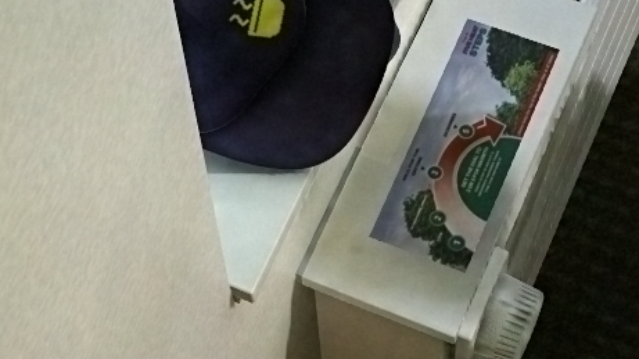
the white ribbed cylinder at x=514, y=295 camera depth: 144 centimetres.
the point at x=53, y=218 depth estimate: 87 centimetres.
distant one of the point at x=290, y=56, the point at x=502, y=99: The point at x=502, y=99.
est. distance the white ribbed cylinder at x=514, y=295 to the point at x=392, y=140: 15 centimetres.
